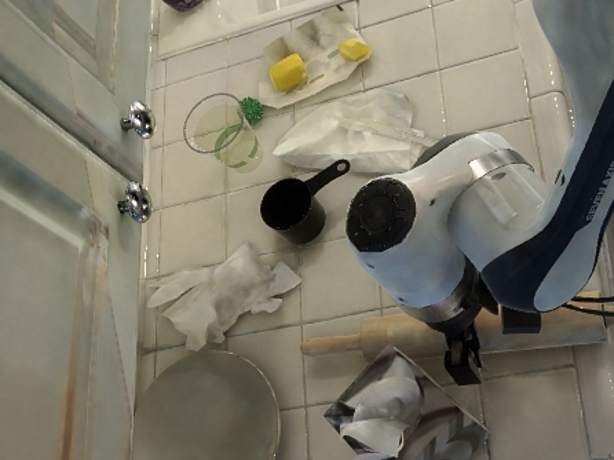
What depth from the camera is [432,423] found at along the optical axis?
99.7cm

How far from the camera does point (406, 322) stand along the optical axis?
113.5 centimetres

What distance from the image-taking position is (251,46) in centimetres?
148.6

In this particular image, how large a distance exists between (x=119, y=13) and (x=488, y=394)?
2.000 feet

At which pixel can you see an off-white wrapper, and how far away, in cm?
(318, 39), 141.9 cm

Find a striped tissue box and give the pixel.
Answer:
(426, 440)

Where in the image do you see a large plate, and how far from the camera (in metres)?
[229,413], 1.235 metres

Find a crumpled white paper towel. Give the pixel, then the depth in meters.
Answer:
(307, 149), 1.339 meters

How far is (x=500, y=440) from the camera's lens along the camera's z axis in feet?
3.59

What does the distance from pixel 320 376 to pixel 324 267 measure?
14.9 centimetres

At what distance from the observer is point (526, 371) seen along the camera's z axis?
1114 mm

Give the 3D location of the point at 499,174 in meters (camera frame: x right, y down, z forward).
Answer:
(0.169, -0.049, 0.845)

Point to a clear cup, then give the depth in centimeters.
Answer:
[209,137], 136.6 centimeters

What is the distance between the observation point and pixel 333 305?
124.7 cm

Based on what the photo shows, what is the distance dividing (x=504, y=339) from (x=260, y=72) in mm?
597

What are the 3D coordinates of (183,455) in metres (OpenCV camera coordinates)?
(-0.161, 0.293, 1.235)

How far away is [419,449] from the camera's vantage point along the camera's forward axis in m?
0.99

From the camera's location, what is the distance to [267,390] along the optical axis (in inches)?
47.37

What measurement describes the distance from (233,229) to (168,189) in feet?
0.47
